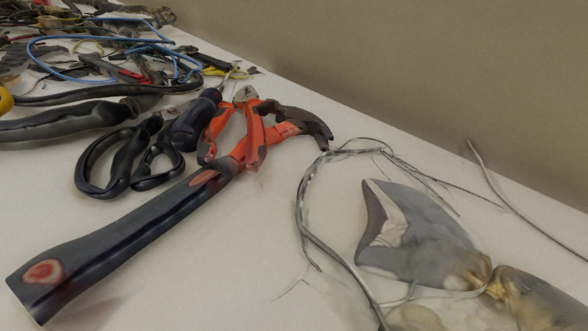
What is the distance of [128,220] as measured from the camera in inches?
6.09

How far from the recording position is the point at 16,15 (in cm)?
41.0

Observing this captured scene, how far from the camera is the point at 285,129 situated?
27.7 cm

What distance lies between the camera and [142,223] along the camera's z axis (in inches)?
6.10

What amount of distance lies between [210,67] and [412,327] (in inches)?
16.36

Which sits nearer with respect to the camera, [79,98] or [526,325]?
[526,325]

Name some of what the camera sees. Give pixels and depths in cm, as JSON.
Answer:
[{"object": "black handled scissors", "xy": [140, 145], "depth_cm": 22.1}, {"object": "navy handled screwdriver", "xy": [201, 110], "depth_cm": 25.0}, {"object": "orange handled combination pliers", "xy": [258, 138], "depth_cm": 22.7}]

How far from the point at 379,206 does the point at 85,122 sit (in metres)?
0.269

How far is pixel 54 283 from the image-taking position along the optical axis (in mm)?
121

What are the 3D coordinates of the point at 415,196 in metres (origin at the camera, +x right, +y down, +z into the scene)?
(0.113, 0.029, 0.233)

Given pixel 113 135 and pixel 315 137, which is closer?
pixel 113 135

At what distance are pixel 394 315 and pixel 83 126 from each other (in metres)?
0.286

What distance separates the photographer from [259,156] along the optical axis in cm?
20.8

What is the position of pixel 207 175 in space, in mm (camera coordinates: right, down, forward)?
(-67, 7, 197)

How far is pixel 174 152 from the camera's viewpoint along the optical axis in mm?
222

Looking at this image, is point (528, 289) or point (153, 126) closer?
point (528, 289)

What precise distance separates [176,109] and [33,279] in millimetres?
204

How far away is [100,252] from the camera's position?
13.7cm
